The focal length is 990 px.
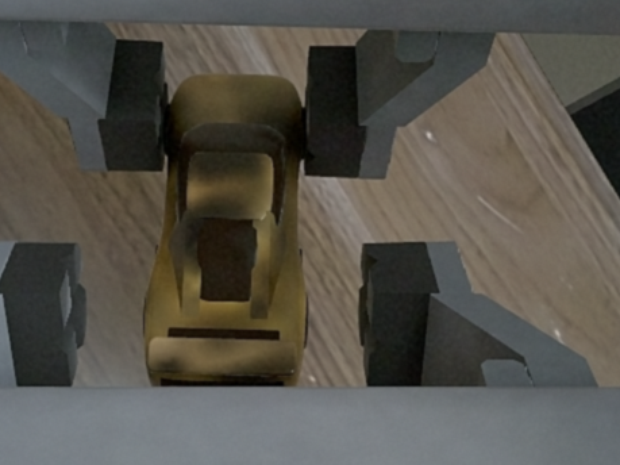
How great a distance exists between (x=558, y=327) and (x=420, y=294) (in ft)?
0.828

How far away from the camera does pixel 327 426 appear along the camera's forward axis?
0.103 meters

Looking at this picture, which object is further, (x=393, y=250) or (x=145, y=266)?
(x=145, y=266)

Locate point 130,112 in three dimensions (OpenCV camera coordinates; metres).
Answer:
(-0.030, -0.020, 0.161)

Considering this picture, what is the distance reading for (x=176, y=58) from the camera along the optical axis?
34.4 centimetres

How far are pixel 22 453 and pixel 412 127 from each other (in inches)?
11.51

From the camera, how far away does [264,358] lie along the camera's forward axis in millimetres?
142

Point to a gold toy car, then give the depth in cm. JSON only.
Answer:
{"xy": [239, 210], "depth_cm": 15.3}

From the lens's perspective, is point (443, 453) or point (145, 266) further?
point (145, 266)

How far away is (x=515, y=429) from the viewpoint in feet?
0.341

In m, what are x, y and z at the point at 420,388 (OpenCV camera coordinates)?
(0.012, 0.017, 0.111)

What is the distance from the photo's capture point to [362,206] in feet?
1.179

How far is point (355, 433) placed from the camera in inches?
4.03

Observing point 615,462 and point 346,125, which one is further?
point 346,125

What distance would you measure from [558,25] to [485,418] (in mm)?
55

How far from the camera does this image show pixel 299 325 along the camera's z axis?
0.489ft

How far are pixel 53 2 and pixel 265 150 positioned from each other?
47 mm

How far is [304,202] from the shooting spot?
35.0 cm
